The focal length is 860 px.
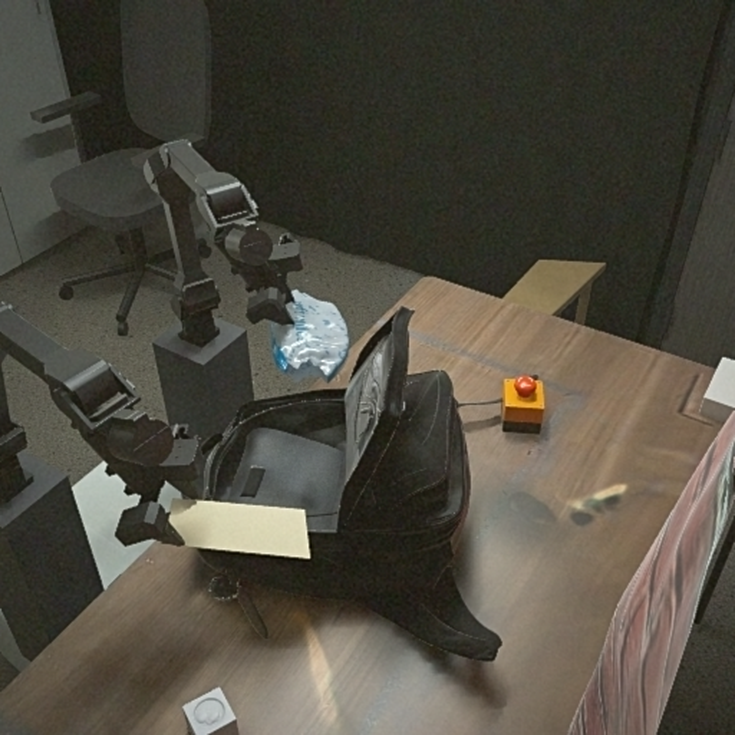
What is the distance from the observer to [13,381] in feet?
9.908

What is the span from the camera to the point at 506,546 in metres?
1.376

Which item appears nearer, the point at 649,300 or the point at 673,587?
the point at 673,587

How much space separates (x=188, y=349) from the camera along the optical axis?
1.775 m

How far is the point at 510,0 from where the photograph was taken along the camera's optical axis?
268.9cm

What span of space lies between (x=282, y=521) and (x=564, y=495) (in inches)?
20.39

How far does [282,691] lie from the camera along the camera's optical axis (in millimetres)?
1183

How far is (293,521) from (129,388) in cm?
30.6

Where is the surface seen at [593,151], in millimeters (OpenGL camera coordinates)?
(741, 708, -2814)

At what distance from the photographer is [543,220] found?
9.937 feet

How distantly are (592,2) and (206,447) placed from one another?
190.9 centimetres

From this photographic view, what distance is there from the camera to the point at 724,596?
2318mm

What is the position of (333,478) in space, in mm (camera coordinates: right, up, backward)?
(-56, -186, -1437)

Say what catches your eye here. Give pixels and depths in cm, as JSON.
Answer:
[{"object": "black backpack", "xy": [342, 447], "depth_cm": 150.7}]

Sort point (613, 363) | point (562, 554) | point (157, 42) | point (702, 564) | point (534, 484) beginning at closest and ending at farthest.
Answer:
point (702, 564)
point (562, 554)
point (534, 484)
point (613, 363)
point (157, 42)

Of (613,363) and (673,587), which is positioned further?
(613,363)

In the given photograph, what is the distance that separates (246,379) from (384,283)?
1673 millimetres

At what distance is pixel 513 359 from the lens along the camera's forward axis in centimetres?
174.4
